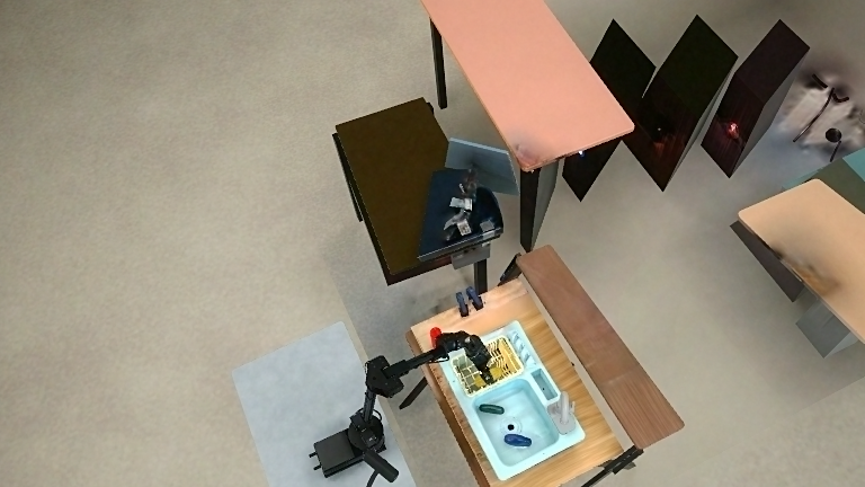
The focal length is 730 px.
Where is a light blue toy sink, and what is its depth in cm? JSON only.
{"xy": [529, 404], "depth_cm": 208.5}
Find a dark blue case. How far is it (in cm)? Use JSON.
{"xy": [445, 241], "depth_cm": 246.9}
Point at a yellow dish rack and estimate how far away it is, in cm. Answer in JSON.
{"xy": [511, 363], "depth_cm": 208.9}
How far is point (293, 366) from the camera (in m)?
2.250
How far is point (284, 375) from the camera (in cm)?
223.7
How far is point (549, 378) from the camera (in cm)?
206.4
